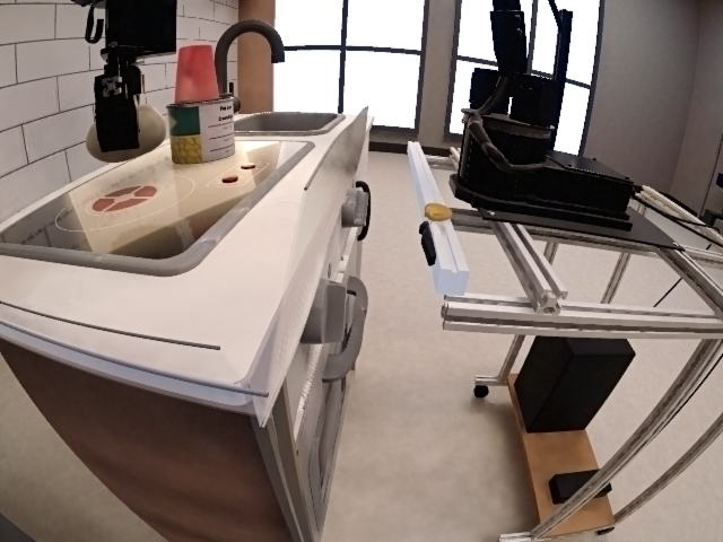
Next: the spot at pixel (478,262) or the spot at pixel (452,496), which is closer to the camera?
The spot at pixel (452,496) is nearer.
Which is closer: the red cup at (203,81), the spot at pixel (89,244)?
The spot at pixel (89,244) is closer to the camera.
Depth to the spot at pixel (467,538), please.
Somewhere near 0.575 meters.
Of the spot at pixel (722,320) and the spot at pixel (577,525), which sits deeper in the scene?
The farther one is the spot at pixel (577,525).
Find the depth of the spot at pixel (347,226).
0.364 meters.
